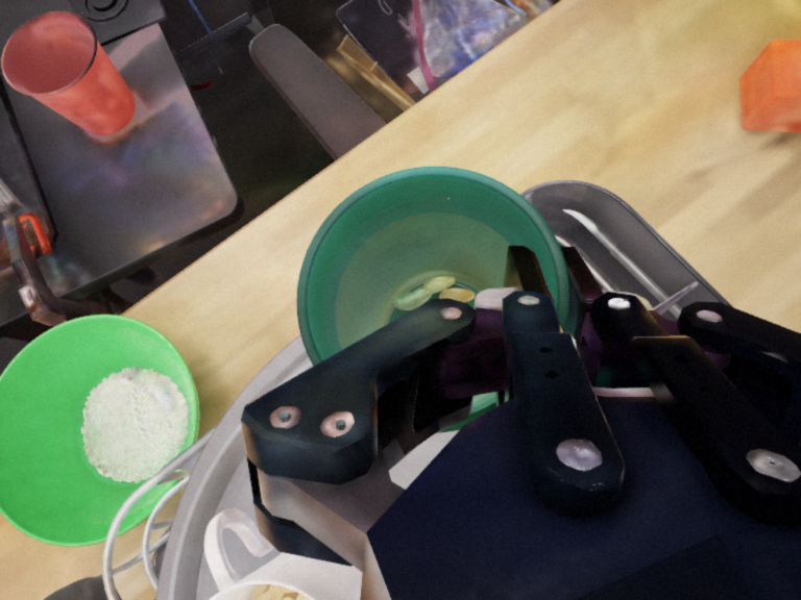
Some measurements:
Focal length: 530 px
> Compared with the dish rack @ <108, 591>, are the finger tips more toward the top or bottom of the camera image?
Top.
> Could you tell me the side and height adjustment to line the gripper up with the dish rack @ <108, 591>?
0.207 m to the left; 0.210 m down.
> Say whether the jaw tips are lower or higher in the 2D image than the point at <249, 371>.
Higher.
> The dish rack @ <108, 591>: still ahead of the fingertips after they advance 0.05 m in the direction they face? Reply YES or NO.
NO.
